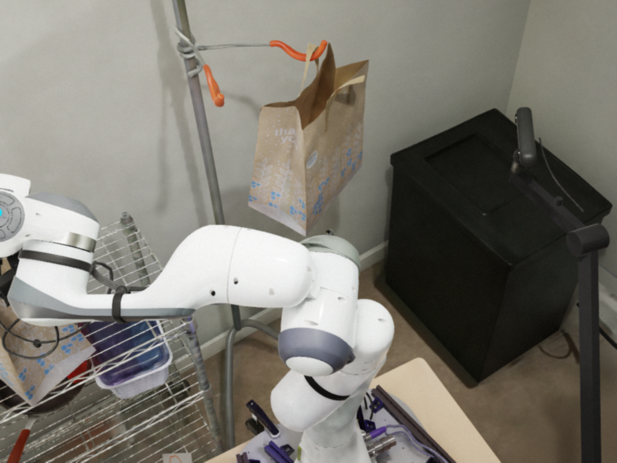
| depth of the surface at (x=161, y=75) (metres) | 1.78 |
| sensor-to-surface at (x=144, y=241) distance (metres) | 1.80 |
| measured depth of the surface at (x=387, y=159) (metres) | 2.59 |
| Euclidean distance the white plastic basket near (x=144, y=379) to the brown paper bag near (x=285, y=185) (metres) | 0.61 |
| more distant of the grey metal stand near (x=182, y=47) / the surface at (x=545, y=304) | surface at (x=545, y=304) |
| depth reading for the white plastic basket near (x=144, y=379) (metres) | 1.75 |
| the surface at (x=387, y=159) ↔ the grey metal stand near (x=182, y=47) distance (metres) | 1.17 |
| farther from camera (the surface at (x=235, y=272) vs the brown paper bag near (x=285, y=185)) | brown paper bag near (x=285, y=185) |
